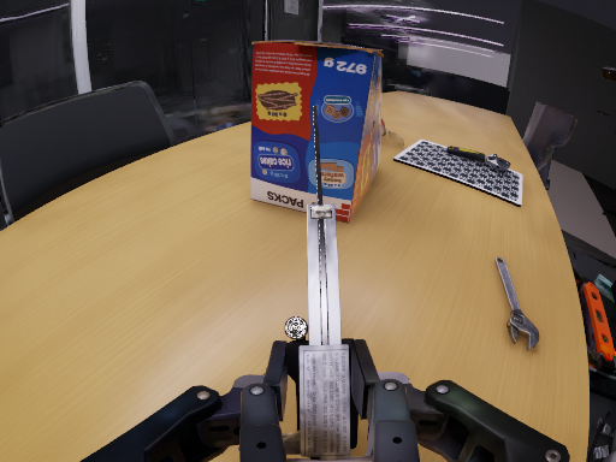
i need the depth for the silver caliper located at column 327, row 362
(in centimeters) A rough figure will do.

Around 13 centimeters.

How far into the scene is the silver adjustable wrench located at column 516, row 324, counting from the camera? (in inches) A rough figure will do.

Around 9 inches.

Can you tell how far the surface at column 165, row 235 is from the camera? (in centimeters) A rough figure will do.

Around 36 centimeters.

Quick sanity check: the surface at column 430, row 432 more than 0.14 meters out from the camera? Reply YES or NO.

NO.

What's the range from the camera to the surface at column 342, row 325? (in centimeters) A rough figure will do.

Around 25 centimeters.

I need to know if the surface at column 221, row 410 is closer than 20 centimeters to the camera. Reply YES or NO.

YES.

